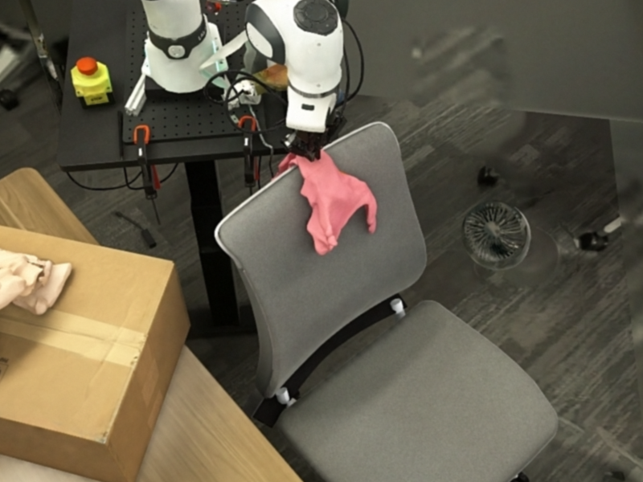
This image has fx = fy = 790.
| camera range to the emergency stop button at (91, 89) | 169 cm |
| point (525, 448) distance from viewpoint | 171 cm |
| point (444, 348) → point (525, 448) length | 28 cm |
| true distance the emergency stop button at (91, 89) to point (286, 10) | 67 cm |
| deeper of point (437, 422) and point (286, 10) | point (437, 422) |
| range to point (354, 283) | 165 cm |
